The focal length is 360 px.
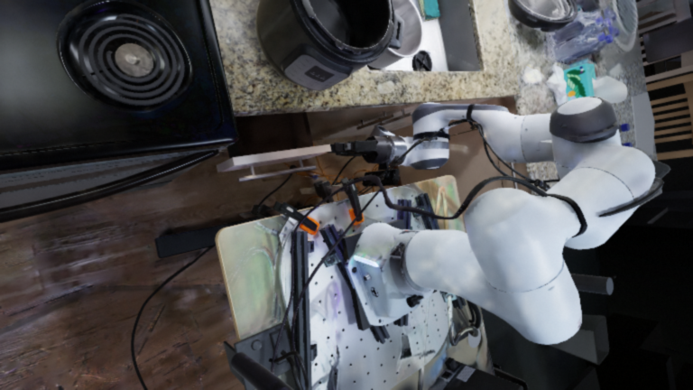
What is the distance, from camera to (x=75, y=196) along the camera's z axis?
59.2 cm

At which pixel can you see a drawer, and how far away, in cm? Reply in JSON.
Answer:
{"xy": [277, 140], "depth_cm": 92.5}

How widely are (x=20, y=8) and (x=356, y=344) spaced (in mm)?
821

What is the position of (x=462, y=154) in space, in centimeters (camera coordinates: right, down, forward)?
(51.9, -18.0, 163.3)

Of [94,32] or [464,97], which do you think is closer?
[94,32]

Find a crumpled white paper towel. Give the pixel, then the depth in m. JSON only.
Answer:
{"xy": [556, 79], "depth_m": 1.490}

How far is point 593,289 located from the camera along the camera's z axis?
0.76 meters

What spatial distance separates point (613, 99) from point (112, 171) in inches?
67.60

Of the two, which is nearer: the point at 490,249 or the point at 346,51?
the point at 490,249

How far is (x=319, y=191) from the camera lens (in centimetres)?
89.3

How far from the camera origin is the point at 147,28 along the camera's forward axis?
1.962ft

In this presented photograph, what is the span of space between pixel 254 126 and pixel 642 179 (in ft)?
2.53

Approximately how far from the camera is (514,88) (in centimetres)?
133.5

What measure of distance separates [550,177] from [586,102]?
2.891ft

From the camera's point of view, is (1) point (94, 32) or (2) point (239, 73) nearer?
(1) point (94, 32)

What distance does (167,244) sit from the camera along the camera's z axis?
1.33 m

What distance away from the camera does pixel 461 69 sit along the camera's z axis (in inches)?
51.56

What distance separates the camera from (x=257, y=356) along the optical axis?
0.69m

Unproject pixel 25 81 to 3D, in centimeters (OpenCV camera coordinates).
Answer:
(-45.0, -15.9, 51.2)
